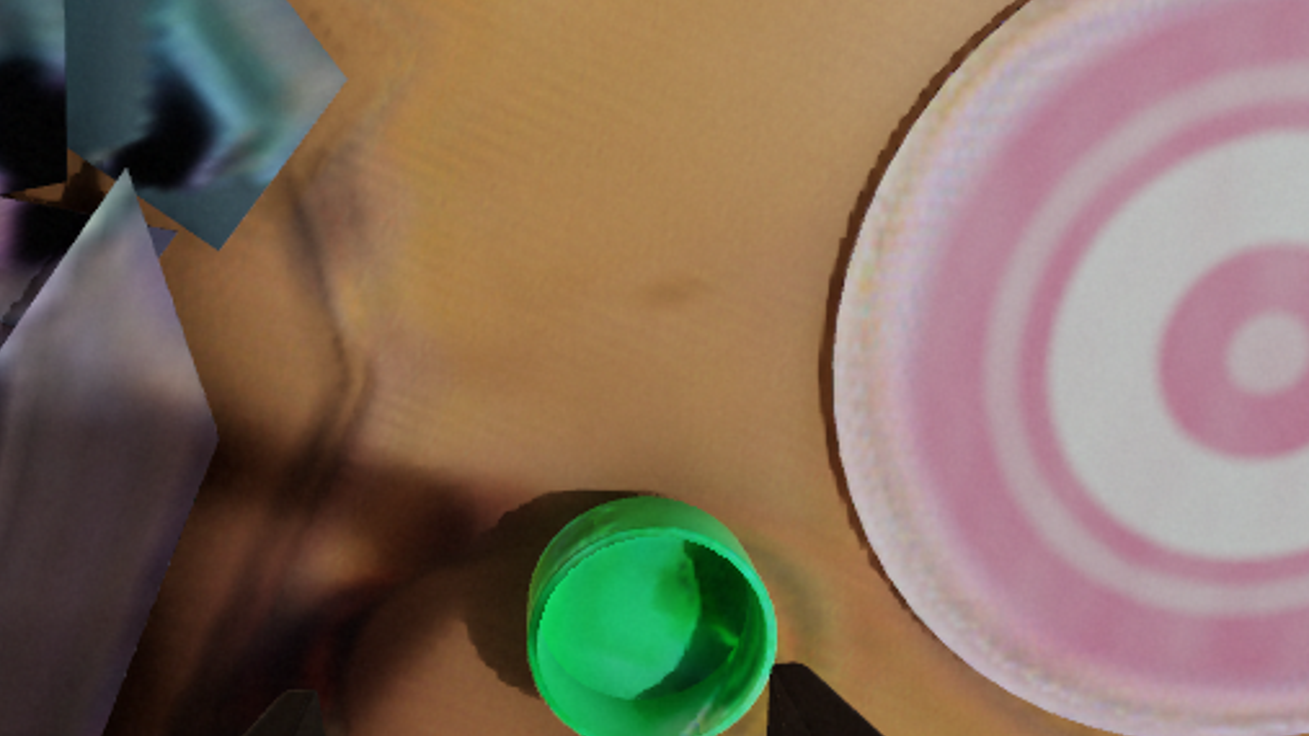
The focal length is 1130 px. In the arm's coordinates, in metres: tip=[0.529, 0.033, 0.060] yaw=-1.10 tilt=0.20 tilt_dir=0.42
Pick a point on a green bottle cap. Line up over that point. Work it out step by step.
Green bottle cap: at (664, 670)
Where the gripper would land: (534, 540)
Offset right in the image ≈ 0.016 m
Offset up in the image ≈ -0.018 m
Image right, in the arm's axes = (cos(yaw), sin(yaw)) = (cos(-1.10), sin(-1.10)) = (0.454, -0.891)
Image up, in the arm's axes = (-sin(yaw), cos(yaw)) = (0.891, 0.454)
Move = offset right × image right + offset up × image up = 0.016 × (0.454, -0.891) + (-0.018) × (0.891, 0.454) = (-0.009, -0.022) m
New position = tip + move = (0.529, 0.033) + (-0.009, -0.022) = (0.520, 0.011) m
Distance to move = √((-0.009)² + (-0.022)²) = 0.024 m
Lined up to begin with (within 0.02 m)? 0.024 ≥ 0.02, so no
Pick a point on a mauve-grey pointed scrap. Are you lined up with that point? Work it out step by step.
Mauve-grey pointed scrap: at (58, 448)
Where the gripper would land: (534, 540)
Offset right in the image ≈ -0.054 m
Offset up in the image ≈ 0.019 m
Image right, in the arm's axes = (cos(yaw), sin(yaw)) = (cos(-1.10), sin(-1.10)) = (0.454, -0.891)
Image up, in the arm's axes = (-sin(yaw), cos(yaw)) = (0.891, 0.454)
Move = offset right × image right + offset up × image up = -0.054 × (0.454, -0.891) + 0.019 × (0.891, 0.454) = (-0.008, 0.057) m
New position = tip + move = (0.529, 0.033) + (-0.008, 0.057) = (0.521, 0.090) m
Distance to move = √((-0.008)² + 0.057²) = 0.058 m
Lined up (within 0.02 m)? 0.058 ≥ 0.02, so no
